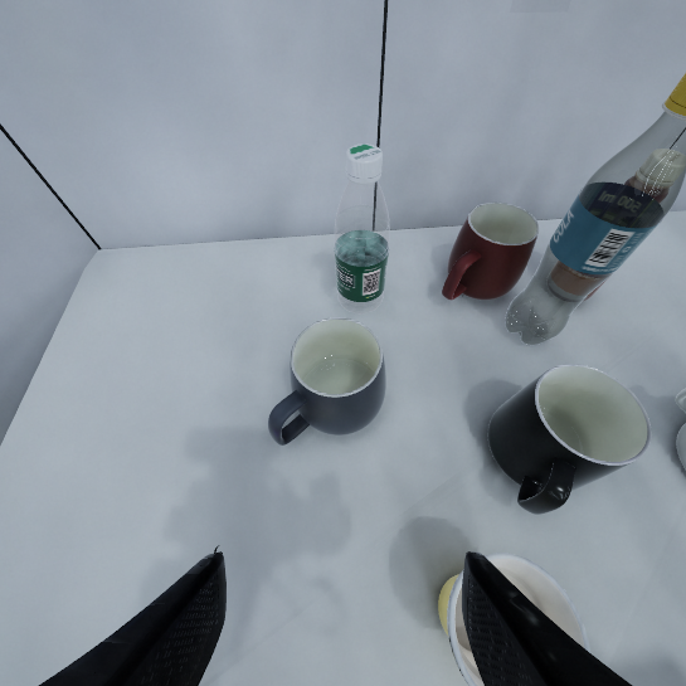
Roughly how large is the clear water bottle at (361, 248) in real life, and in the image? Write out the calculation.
Actual span ≈ 17.3 cm
Edge pixels: (358, 314), (366, 143)
Apparent span = √((366 - 358)² + (314 - 143)²) = 171 px
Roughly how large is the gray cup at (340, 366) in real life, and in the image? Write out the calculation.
Actual span ≈ 10.5 cm
Edge pixels: (319, 430), (355, 321)
Apparent span = √((355 - 319)² + (430 - 321)²) = 115 px
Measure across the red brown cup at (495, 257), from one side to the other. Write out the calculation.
Actual span ≈ 8.7 cm
Edge pixels: (455, 241), (524, 269)
Apparent span = √((524 - 455)² + (269 - 241)²) = 74 px
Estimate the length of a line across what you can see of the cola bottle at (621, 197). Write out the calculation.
Actual span ≈ 6.2 cm
Edge pixels: (594, 172), (655, 228)
Apparent span = √((655 - 594)² + (228 - 172)²) = 83 px
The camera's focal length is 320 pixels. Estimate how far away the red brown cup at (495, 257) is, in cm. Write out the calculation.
Distance = focal length × actual span / apparent span = 320 × 8.7 / 74 = 37.6 cm
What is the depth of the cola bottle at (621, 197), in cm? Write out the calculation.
Distance = focal length × actual span / apparent span = 320 × 6.2 / 83 = 23.9 cm
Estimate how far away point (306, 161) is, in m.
0.399
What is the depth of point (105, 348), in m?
0.376
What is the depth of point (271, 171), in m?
0.405
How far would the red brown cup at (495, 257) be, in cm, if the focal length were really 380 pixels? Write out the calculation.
Distance = focal length × actual span / apparent span = 380 × 8.7 / 74 = 44.7 cm
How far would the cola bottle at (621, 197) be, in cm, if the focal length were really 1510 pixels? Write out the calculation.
Distance = focal length × actual span / apparent span = 1510 × 6.2 / 83 = 112.8 cm
